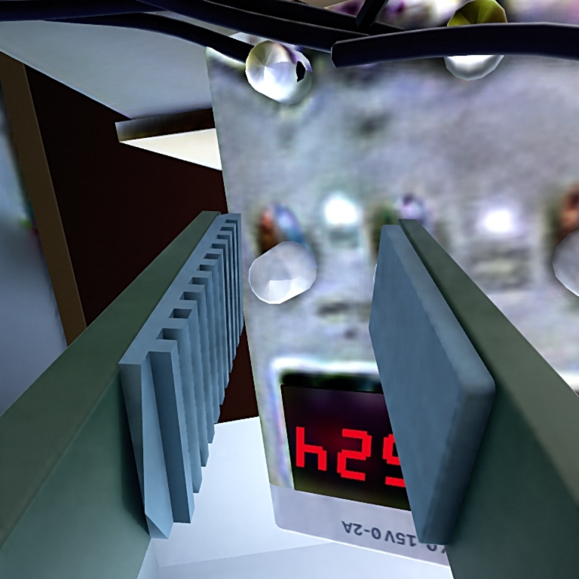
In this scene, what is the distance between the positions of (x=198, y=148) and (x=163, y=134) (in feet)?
0.327

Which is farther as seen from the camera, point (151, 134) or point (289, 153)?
point (151, 134)

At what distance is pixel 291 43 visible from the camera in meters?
0.092

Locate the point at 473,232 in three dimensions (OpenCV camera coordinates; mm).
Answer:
(42, -13, 96)

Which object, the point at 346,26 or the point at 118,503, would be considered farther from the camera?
the point at 346,26

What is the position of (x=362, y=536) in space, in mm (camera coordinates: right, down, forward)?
(22, 76, 131)

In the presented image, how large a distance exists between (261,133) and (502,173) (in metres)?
0.058

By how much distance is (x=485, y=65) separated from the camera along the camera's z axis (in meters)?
0.081

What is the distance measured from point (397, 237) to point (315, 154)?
0.144ft

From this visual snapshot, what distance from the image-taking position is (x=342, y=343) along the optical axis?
4.56 inches

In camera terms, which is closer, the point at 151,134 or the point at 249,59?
the point at 249,59

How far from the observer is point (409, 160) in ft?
0.319

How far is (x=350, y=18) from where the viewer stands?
0.281 ft

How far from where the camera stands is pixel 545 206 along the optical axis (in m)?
0.090

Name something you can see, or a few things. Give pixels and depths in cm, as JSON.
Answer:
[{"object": "dark cable", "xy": [376, 7], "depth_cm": 7.9}]

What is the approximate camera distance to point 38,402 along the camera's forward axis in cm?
3.2

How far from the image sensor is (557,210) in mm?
89
